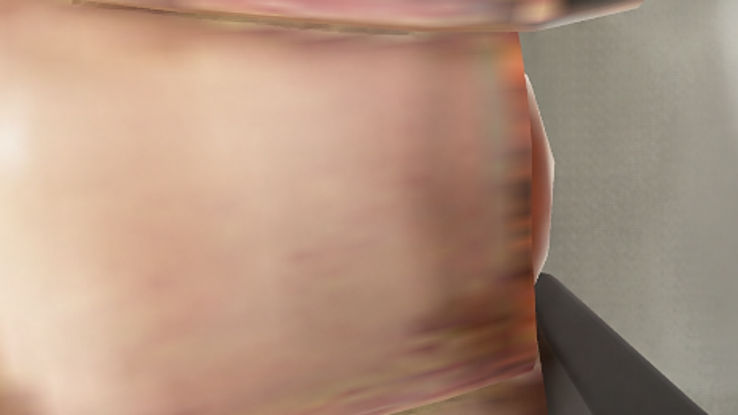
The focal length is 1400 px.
What's the camera depth reading for the spot at pixel (279, 18)? Report lengths in cm. Answer: Approx. 8.4 centimetres
Work out how far the spot at pixel (91, 59) is from the camera's viewpoint. Report lengths in cm. Answer: Approx. 8.2 centimetres
What distance separates the spot at pixel (453, 247) from the camera? Report lengths in cm. Answer: Approx. 8.8 centimetres
Find the distance between the spot at pixel (304, 285) and the camera. Report lengths in cm. Answer: Approx. 8.7 centimetres
Can you tell how far the spot at pixel (87, 292) is from the camera? Report lengths in cm. Answer: Approx. 8.2 centimetres
dist the spot at pixel (304, 285) to the spot at pixel (279, 18)? Report lengths in cm. Answer: Approx. 1.7 centimetres
